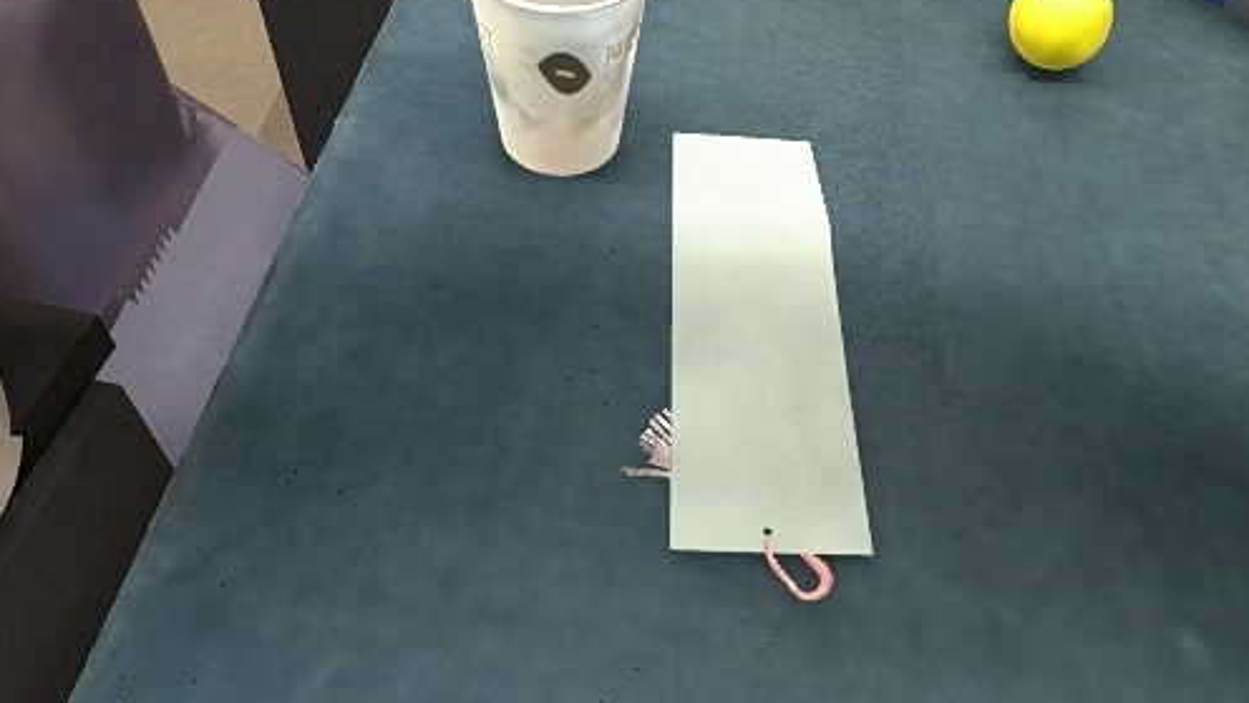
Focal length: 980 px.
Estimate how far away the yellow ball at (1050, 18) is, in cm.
47.1
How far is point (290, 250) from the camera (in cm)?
39.0
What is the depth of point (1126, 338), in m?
0.415
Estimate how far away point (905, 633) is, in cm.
32.3
